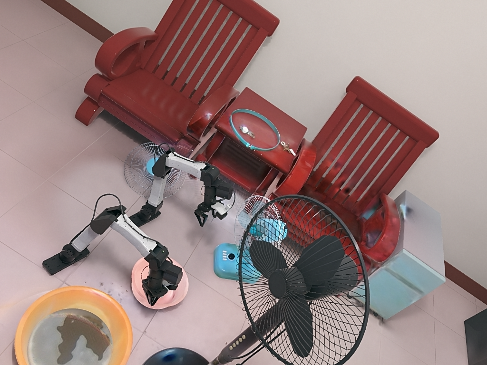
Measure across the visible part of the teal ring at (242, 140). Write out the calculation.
Actual size ≈ 33.2 cm
Opposite edges: (234, 110), (273, 149)
Apparent size = √((273 − 234)² + (149 − 110)²) = 55 px
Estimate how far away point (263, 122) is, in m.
2.638
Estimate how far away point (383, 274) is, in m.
2.419
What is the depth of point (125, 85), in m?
2.466
